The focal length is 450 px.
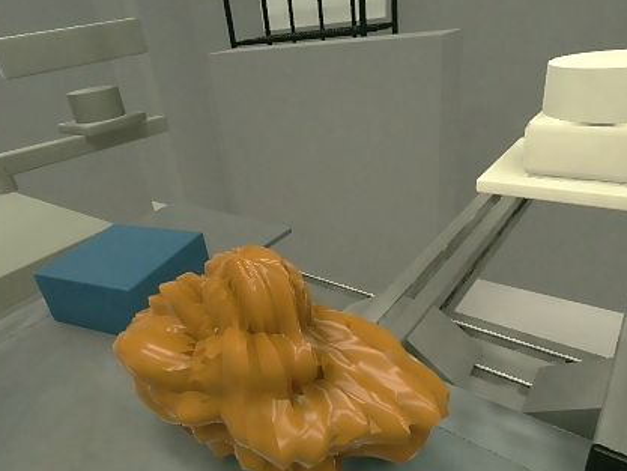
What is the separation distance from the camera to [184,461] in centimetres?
20.4

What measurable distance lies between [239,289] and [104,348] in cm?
16.9

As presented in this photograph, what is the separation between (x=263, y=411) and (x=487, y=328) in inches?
6.59

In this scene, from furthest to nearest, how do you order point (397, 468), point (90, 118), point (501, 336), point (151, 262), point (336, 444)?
point (90, 118), point (151, 262), point (501, 336), point (397, 468), point (336, 444)

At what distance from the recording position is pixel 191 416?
0.172 m

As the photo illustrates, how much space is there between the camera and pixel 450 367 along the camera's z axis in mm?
235

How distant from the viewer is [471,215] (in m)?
0.352

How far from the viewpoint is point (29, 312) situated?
1.091 feet

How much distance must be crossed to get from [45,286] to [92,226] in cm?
20.0

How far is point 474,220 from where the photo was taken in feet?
1.184

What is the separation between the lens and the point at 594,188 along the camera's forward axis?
343 millimetres

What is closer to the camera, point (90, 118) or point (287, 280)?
point (287, 280)

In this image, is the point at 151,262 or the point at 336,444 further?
the point at 151,262

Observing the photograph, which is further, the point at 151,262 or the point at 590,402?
the point at 151,262

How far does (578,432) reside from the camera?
19.8 cm

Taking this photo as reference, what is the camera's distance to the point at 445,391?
16.2 centimetres

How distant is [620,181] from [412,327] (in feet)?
0.720

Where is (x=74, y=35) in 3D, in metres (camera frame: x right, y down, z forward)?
(-0.369, -0.306, 0.680)

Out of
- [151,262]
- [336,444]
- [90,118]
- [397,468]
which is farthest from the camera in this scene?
[90,118]

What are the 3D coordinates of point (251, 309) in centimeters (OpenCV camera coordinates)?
(-2.3, 2.8, 16.4)

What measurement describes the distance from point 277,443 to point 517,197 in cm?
30.7

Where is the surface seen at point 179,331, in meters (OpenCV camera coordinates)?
(-0.057, 0.041, 0.185)

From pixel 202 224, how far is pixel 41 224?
0.695 ft
